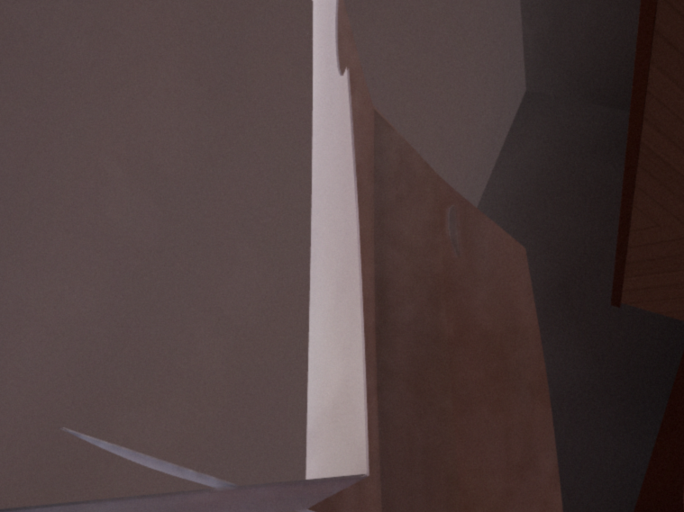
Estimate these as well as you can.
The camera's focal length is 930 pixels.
Does the spot at x=376, y=336 appear deeper in the image than the spot at x=543, y=408?
=> Nope.
Of the spot at x=470, y=488 and the spot at x=313, y=283, which has the smaller depth?
=> The spot at x=313, y=283.
Checking: how far is the spot at x=498, y=368 from my camera right now?
=> Approx. 43.7 centimeters.
Please tell me the depth of the spot at x=402, y=192 as seen from the camera.
=> Approx. 37.9 centimeters.
